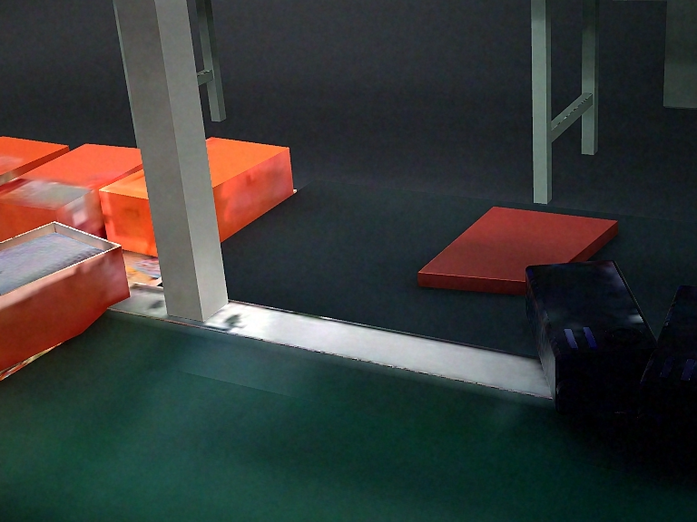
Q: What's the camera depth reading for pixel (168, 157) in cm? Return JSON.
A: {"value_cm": 88.4}
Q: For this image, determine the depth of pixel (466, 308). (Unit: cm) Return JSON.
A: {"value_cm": 92.8}
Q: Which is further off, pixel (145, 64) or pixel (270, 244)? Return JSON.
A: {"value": "pixel (270, 244)"}
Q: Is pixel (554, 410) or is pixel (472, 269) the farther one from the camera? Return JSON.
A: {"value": "pixel (472, 269)"}
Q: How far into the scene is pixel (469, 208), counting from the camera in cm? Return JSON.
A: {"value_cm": 113.1}
